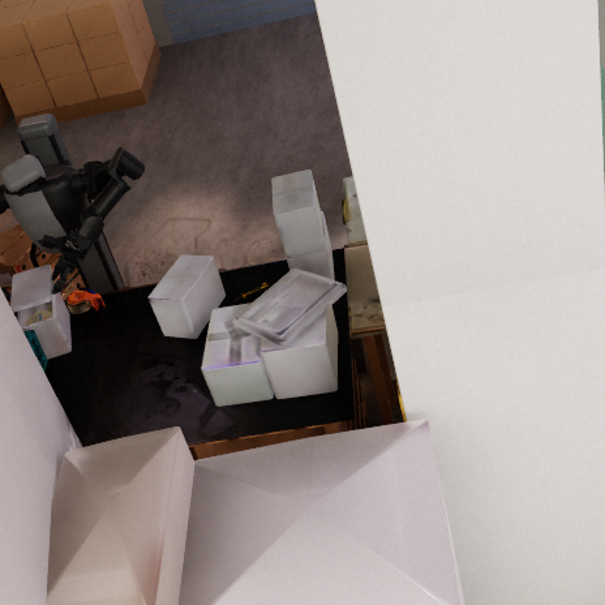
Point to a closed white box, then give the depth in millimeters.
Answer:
(181, 284), 3618 millimeters

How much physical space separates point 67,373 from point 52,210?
0.683 meters

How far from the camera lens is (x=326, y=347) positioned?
3.131m

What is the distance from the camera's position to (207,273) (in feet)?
12.101

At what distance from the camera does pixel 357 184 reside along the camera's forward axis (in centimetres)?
220.0

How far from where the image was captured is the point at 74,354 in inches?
147.85

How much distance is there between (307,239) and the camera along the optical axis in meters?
3.554

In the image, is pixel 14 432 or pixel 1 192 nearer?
pixel 14 432

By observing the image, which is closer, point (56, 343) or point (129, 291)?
point (56, 343)

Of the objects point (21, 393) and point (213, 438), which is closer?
point (21, 393)

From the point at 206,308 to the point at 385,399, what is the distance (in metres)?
0.785

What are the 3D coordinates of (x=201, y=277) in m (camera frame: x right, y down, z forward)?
(-0.389, -0.098, 3.646)

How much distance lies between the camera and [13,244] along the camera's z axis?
467.9cm

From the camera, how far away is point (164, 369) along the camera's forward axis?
3.551 metres

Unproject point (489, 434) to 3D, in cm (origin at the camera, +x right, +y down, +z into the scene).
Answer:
(53.0, 37.5, 269.5)

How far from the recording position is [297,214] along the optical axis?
348.5cm

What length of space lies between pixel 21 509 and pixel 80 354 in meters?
1.585

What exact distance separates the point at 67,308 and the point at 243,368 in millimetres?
1174

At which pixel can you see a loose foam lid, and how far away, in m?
[308,291], 3.321 m
